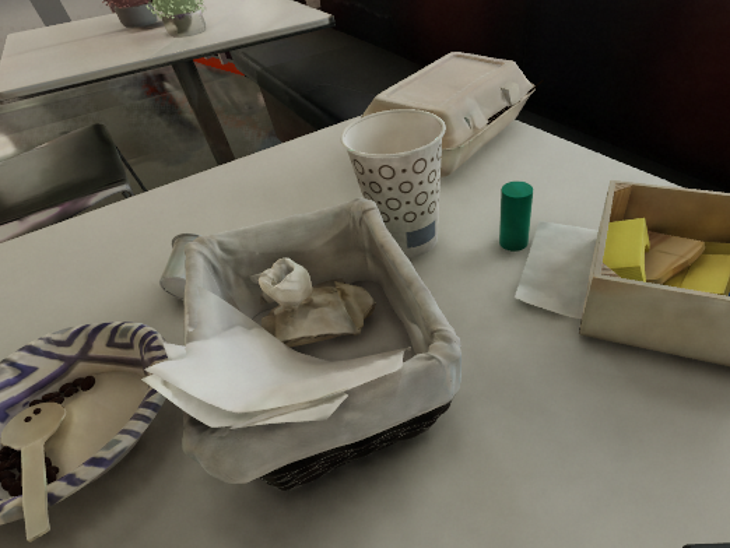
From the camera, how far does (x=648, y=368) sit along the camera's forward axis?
0.929 feet

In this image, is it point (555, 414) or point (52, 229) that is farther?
point (52, 229)

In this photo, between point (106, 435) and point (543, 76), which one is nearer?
point (106, 435)

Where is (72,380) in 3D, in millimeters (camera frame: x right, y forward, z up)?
(-218, 386, -87)

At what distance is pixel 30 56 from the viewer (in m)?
1.276

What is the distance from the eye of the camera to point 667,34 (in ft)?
2.726

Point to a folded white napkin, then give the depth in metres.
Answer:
[238,387], 0.229 metres

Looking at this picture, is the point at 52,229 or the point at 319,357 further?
the point at 52,229

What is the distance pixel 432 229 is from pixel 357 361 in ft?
0.546

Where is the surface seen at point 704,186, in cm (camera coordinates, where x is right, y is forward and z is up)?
(73.6, 82.9, 18.5)

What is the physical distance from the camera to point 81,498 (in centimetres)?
31.0

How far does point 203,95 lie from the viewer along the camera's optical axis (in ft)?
4.737

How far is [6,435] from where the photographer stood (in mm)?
347

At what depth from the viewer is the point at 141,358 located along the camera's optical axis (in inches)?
14.32

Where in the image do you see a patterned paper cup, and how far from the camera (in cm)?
(410,168), 35.7 cm

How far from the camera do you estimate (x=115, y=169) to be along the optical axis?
1.356 metres

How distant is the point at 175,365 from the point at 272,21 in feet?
4.090

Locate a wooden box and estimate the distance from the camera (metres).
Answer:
[630, 320], 0.284 metres

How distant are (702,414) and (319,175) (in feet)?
1.582

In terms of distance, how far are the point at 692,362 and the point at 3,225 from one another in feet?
4.974
